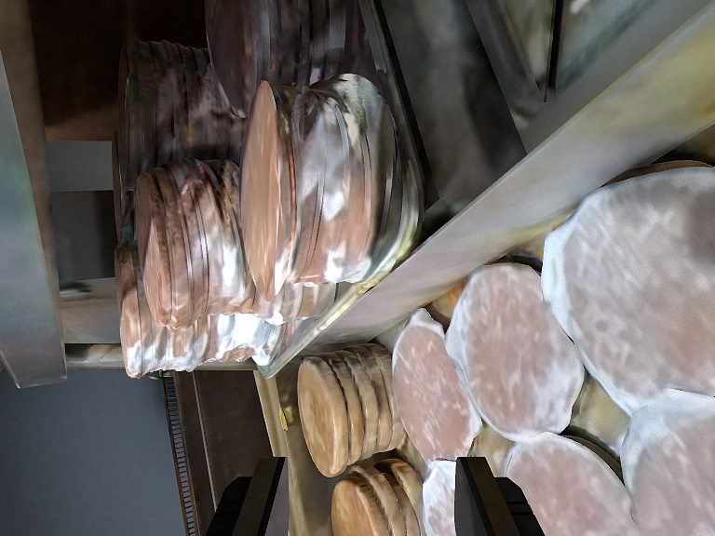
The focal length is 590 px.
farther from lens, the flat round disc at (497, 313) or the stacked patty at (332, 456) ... the stacked patty
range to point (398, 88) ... 31.0 cm
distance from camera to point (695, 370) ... 25.1 cm
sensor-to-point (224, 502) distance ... 13.6 cm
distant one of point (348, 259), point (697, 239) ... point (348, 259)
